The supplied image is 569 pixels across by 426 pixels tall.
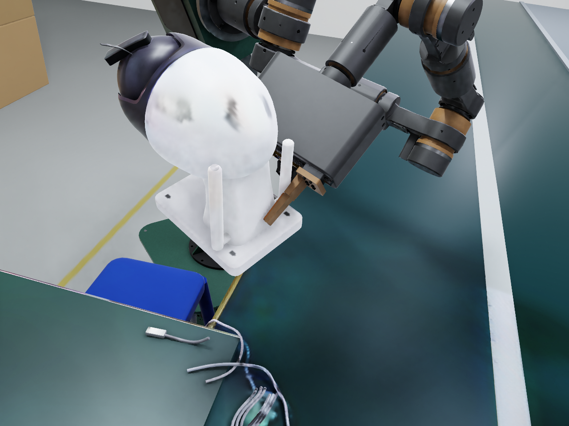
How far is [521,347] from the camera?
724 mm

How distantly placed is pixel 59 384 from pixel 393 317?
0.501 meters

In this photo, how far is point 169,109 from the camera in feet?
1.224

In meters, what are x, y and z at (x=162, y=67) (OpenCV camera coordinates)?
(-0.104, -0.124, 0.385)

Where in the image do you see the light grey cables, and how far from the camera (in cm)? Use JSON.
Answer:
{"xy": [192, 369], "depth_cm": 61.7}

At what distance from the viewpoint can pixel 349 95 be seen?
0.459m

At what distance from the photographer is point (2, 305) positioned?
0.681 meters

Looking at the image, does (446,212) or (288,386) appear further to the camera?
(446,212)

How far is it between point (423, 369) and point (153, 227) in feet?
4.168

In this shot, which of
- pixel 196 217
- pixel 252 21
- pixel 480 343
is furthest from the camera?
pixel 252 21

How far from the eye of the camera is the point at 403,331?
2.382 feet

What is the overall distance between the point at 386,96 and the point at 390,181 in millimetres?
376

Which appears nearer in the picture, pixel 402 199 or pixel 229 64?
pixel 229 64

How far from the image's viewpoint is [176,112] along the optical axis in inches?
14.60

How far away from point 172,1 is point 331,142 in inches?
31.50

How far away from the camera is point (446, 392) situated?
0.641 meters

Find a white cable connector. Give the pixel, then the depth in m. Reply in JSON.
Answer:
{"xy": [162, 333], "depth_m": 0.659}

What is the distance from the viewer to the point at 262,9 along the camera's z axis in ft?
2.730

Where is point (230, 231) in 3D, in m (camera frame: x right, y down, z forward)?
(-0.055, 0.019, 0.454)
